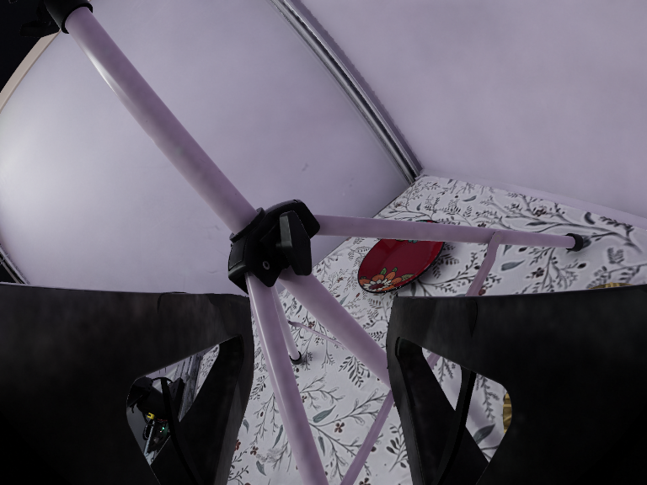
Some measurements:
**closer to camera: the spot at x=470, y=230 or the music stand near x=261, y=233?
(A) the spot at x=470, y=230 (B) the music stand near x=261, y=233**
B

**Of the spot at x=457, y=40 and the spot at x=575, y=60, which lies nearer to the camera?
(A) the spot at x=575, y=60 (B) the spot at x=457, y=40**
A

**camera to the spot at x=520, y=285 distance pls
(A) 19.1 cm (B) 29.8 cm**
B

